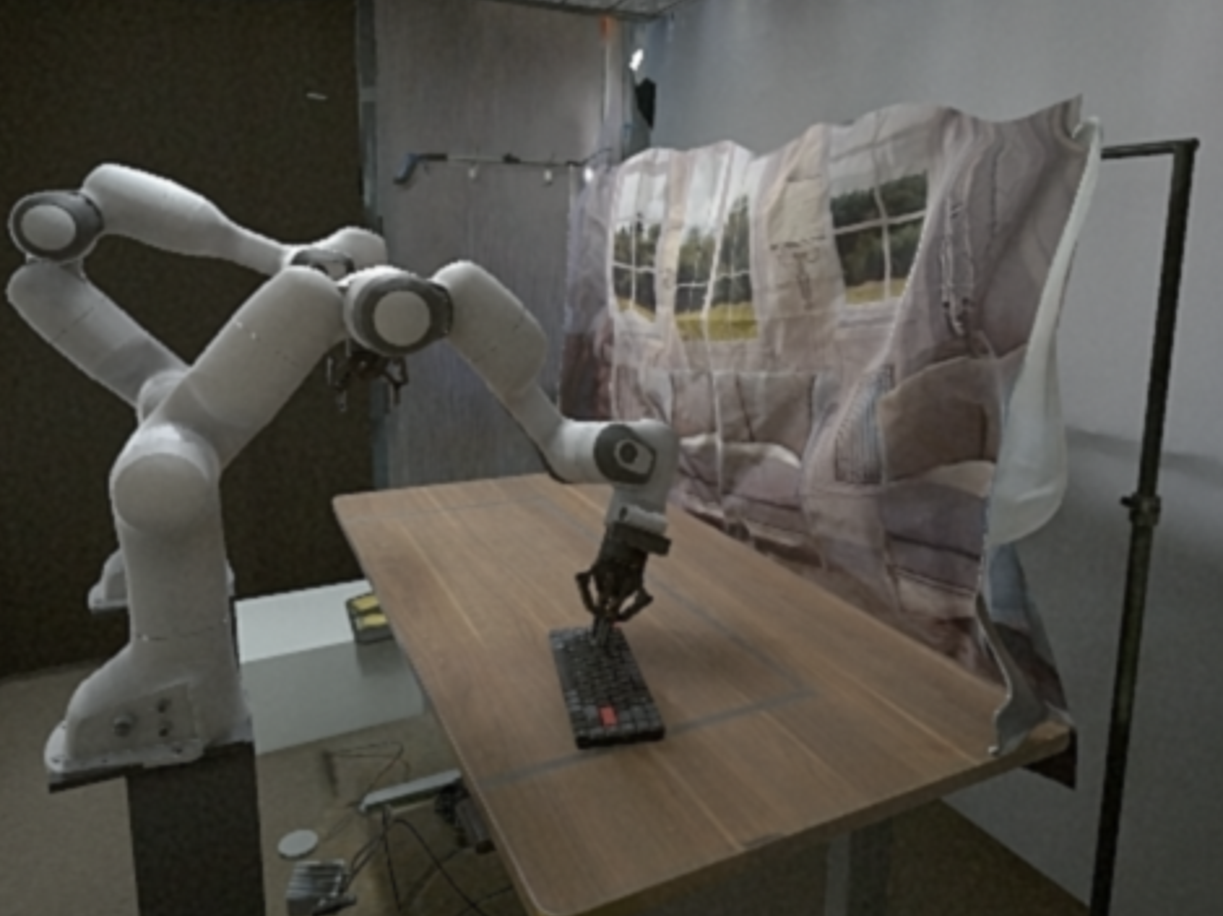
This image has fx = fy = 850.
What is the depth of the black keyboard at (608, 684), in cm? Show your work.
True size ≈ 11.7 cm
Edges: (562, 696), (642, 676)
Apparent size = sqrt((642 - 562)^2 + (696 - 676)^2) = 82 px
Depth = focal length * true size / apparent size = 850 * 11.7 / 82 = 121.3 cm
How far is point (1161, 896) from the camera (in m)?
1.811
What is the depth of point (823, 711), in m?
1.148
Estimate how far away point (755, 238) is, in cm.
156.4
